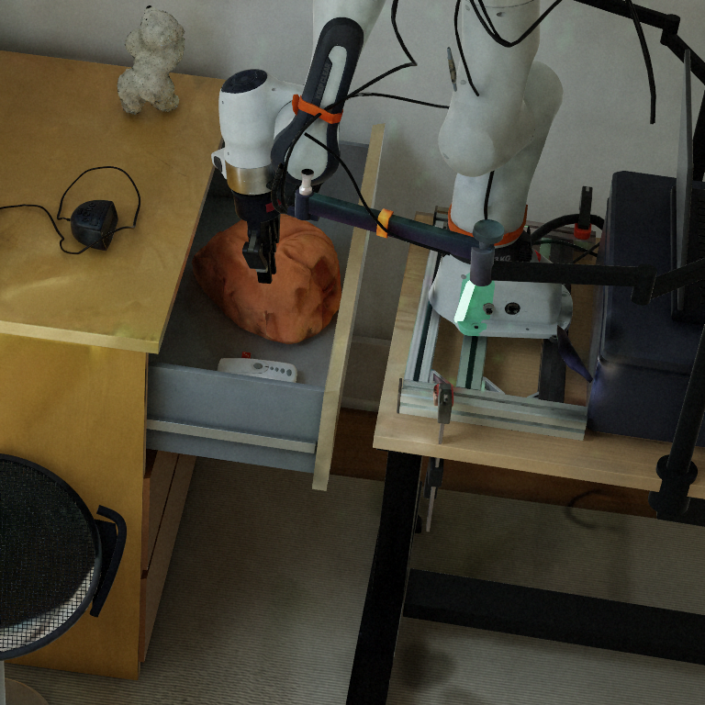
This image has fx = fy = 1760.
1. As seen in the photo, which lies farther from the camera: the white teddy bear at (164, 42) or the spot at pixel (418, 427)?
the white teddy bear at (164, 42)
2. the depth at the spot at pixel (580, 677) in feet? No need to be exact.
about 10 ft
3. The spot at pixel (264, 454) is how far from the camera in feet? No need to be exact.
about 9 ft
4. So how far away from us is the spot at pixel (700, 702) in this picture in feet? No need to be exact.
about 10 ft
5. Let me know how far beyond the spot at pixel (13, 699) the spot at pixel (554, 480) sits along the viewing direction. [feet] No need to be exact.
about 2 ft
